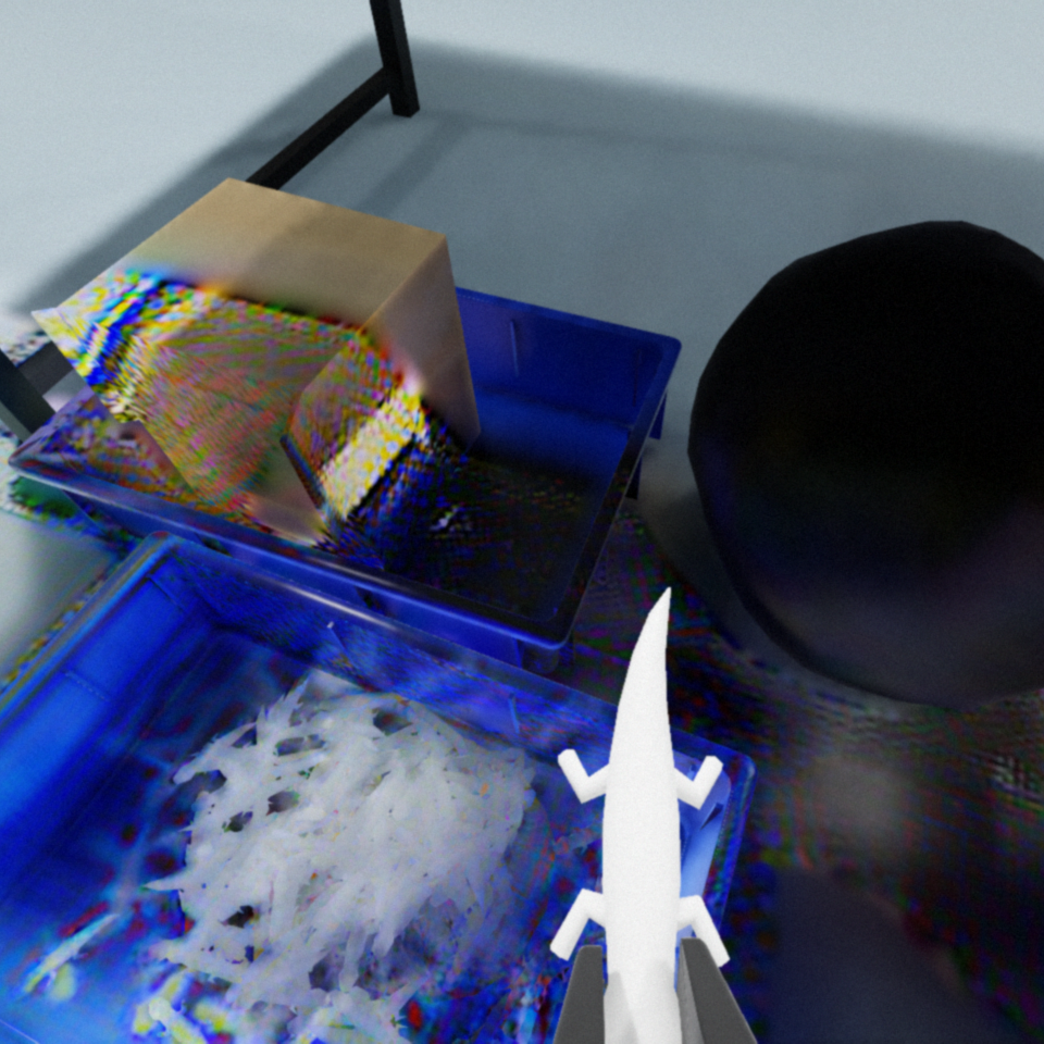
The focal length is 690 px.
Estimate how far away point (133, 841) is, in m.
0.650
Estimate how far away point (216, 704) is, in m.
0.725
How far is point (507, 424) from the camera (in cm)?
95.1
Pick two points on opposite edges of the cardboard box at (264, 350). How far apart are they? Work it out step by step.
Physical size ≈ 38.2 cm
Edges: (205, 502), (322, 202)
Size in pixels = √((322 - 205)² + (502 - 202)²) = 322 px
